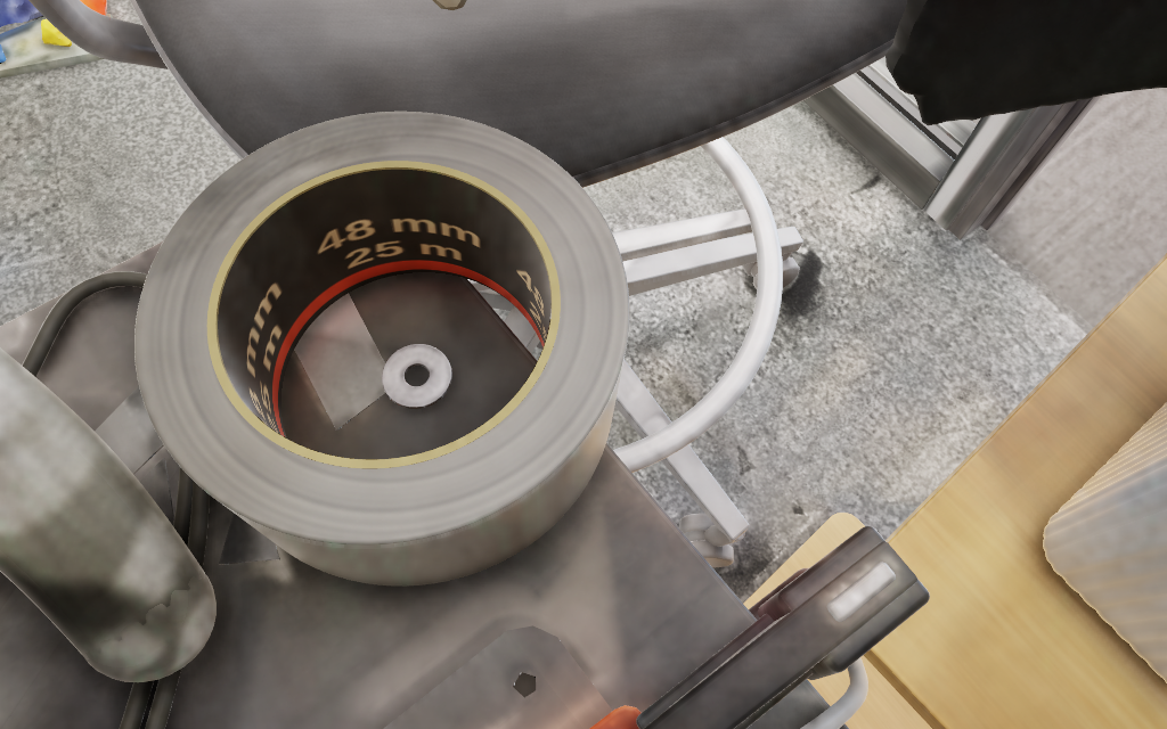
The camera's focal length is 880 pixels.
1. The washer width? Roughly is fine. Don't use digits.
Two centimetres
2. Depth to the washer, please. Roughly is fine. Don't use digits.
Twenty-five centimetres
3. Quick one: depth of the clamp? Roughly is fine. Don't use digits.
Eighteen centimetres
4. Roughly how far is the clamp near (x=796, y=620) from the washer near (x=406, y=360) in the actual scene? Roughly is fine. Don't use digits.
Thirteen centimetres
